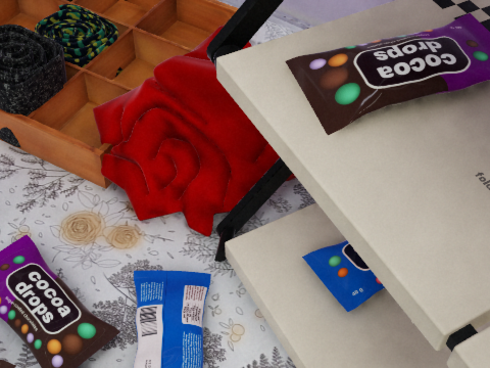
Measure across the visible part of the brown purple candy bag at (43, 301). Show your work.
Real size: about 5.4 cm
Edges: (13, 329), (64, 283)
Size in pixels = sqrt((64 - 13)^2 + (329 - 283)^2) = 69 px
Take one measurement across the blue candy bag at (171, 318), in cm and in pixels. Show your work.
Real size: about 5.5 cm
Edges: (136, 318), (203, 319)
Size in pixels = sqrt((203 - 136)^2 + (319 - 318)^2) = 67 px
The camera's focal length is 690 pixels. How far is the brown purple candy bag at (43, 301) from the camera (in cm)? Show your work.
Depth = focal length * real size / size in pixels = 690 * 5.4 / 69 = 54.0 cm
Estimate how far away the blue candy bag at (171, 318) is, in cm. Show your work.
Depth = focal length * real size / size in pixels = 690 * 5.5 / 67 = 56.6 cm
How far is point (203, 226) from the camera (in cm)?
64.1
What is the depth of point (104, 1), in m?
0.846
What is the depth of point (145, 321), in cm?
56.6
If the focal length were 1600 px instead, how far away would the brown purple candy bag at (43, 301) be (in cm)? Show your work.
Depth = focal length * real size / size in pixels = 1600 * 5.4 / 69 = 125.2 cm
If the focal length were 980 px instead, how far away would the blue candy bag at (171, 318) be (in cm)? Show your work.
Depth = focal length * real size / size in pixels = 980 * 5.5 / 67 = 80.4 cm
